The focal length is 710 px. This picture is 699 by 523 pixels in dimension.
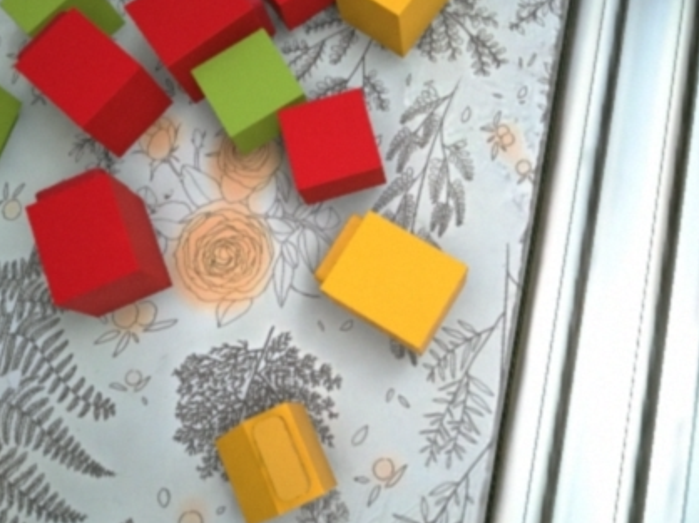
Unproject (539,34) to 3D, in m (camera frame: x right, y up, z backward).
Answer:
(0.075, 0.090, -0.280)

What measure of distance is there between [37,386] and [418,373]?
0.145 meters

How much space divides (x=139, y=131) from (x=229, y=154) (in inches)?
1.48

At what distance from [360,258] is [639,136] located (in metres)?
0.121

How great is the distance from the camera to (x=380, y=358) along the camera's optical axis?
0.261m

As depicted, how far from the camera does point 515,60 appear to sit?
279 mm

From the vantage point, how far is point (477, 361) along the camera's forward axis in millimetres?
256

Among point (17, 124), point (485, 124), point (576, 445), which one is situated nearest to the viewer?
point (576, 445)

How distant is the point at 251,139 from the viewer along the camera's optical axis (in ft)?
0.887

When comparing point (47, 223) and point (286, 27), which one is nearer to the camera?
point (47, 223)

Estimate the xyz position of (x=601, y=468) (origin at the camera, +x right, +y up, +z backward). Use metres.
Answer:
(0.088, -0.072, -0.245)

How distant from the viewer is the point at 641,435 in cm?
25.4

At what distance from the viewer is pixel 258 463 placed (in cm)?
23.0

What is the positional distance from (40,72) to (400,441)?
18.9cm

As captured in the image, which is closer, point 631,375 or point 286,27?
point 631,375

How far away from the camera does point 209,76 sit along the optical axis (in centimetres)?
26.7

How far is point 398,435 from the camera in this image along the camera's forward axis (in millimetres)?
254

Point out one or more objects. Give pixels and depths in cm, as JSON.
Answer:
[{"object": "yellow toy brick", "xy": [428, 279], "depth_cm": 23.2}, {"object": "red toy brick", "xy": [96, 229], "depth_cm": 25.2}, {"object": "green toy brick", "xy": [250, 102], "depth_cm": 26.3}]
